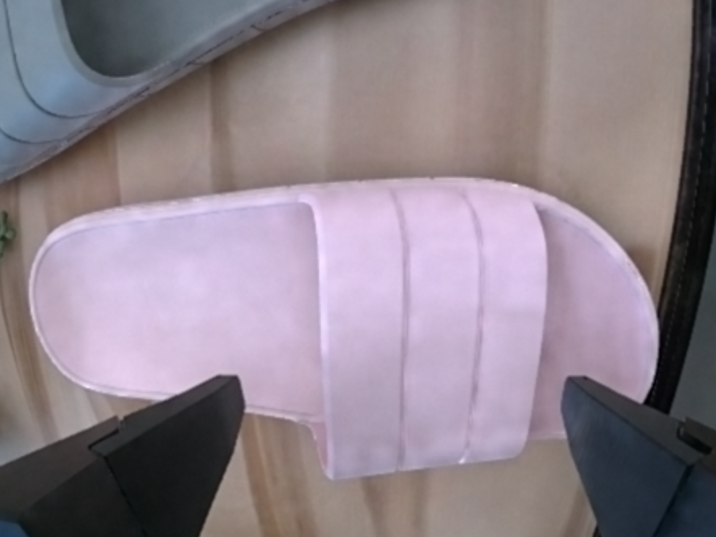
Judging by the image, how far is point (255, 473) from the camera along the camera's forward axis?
234 mm

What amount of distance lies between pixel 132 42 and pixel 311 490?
0.213 metres

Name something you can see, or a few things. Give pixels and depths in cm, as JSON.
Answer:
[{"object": "pink slide", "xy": [292, 311], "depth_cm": 18.1}]

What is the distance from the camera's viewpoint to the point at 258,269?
17.7 cm

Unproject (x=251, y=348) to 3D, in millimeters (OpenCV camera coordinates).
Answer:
(-40, 29, 187)

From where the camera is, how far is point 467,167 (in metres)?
0.184

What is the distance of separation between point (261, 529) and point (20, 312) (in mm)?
172

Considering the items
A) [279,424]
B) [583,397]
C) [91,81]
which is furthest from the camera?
[279,424]

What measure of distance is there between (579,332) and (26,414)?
286mm

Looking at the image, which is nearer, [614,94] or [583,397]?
[583,397]

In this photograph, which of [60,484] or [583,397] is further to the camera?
[583,397]

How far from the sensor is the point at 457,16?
168 mm

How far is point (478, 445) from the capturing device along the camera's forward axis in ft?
0.516

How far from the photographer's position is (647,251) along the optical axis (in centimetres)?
18.4

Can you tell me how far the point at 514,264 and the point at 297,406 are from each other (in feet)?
0.328

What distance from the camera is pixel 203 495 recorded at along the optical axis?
0.096 metres

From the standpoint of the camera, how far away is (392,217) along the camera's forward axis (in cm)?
14.1

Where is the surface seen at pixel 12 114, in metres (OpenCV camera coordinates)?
(-0.114, -0.054, 0.138)
